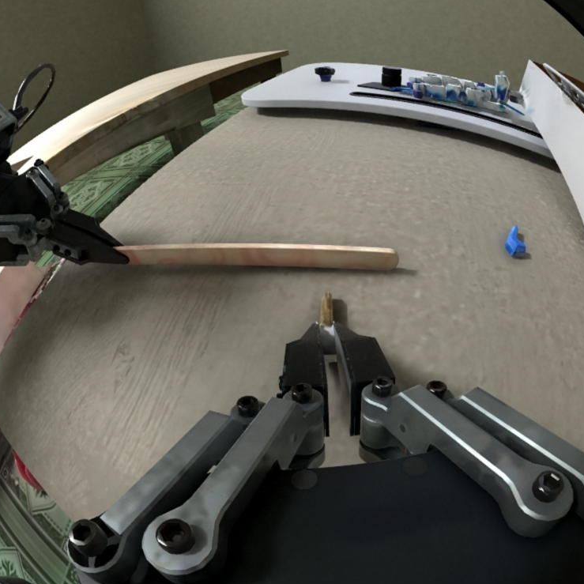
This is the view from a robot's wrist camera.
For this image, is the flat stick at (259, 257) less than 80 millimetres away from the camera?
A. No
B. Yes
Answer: A. No
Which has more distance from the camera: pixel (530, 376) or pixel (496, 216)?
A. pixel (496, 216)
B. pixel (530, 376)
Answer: A. pixel (496, 216)
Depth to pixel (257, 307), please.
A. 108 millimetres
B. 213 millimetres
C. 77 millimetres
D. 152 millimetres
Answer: D. 152 millimetres
